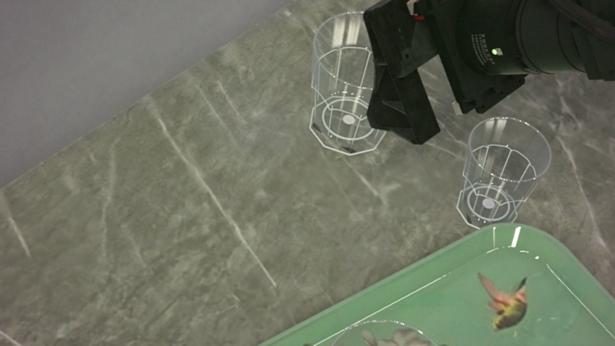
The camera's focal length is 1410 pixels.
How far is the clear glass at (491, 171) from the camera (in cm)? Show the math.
Real span ~ 5.9 cm
Endpoints: (463, 166), (539, 182)
Apparent span = sqrt((539 - 463)**2 + (182 - 166)**2) = 78 px
Distance = focal length * real span / apparent span = 1410 * 5.9 / 78 = 106.7 cm
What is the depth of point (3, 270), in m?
1.016
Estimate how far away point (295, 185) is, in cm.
110.4
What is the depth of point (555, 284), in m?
1.074
